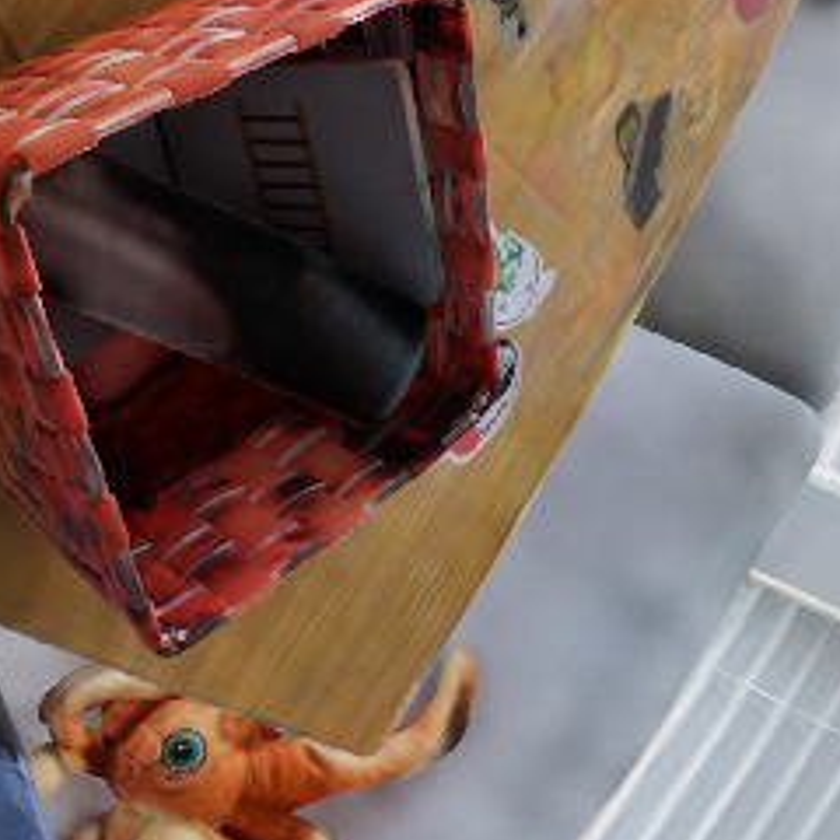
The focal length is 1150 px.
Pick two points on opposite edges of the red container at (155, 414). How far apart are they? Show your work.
Actual span ≈ 13.9 cm
Edge pixels: (134, 18), (353, 527)
Span in the image = √((353 − 134)² + (527 − 18)²) = 554 px
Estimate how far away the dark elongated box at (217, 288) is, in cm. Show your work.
Actual span ≈ 3.7 cm
Edge pixels: (189, 352), (248, 220)
Span in the image = √((248 − 189)² + (352 − 220)²) = 145 px
Distance = focal length × actual span / span in the image = 1150 × 3.7 / 145 = 29.3 cm
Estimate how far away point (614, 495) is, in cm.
127.4
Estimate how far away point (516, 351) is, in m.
0.480
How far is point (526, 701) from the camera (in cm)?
118.9
